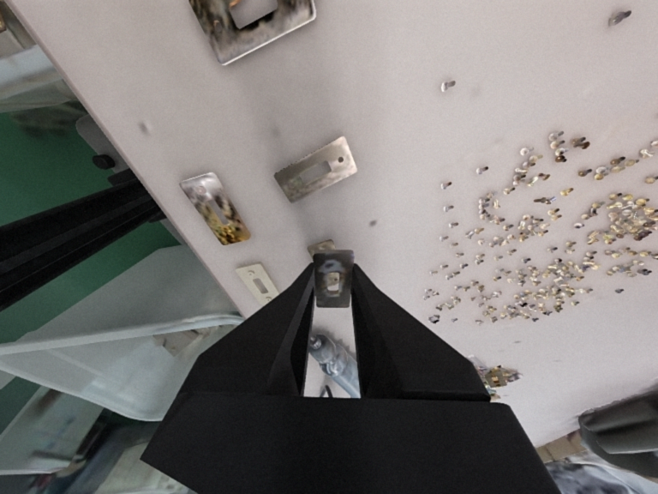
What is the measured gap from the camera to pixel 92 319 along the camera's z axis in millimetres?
598

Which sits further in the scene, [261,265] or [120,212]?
[120,212]

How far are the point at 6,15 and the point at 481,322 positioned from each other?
0.911 m

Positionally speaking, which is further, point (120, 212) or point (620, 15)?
point (120, 212)

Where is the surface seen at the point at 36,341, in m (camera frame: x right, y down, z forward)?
(-0.777, 0.251, 0.505)

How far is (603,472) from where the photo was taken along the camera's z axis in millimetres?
567

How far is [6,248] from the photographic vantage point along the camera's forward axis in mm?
303

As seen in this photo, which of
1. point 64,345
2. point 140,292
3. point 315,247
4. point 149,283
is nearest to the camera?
point 315,247

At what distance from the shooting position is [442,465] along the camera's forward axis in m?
0.032

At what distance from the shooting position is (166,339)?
892 millimetres

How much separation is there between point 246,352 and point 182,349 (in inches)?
47.28

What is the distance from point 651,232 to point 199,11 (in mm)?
310

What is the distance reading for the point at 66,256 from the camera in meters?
0.353

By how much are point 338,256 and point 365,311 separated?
0.036m

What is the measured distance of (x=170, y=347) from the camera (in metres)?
0.914

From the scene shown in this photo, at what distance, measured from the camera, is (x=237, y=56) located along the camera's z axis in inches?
3.27

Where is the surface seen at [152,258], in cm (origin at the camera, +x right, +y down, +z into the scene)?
(-85.0, 5.6, 91.8)
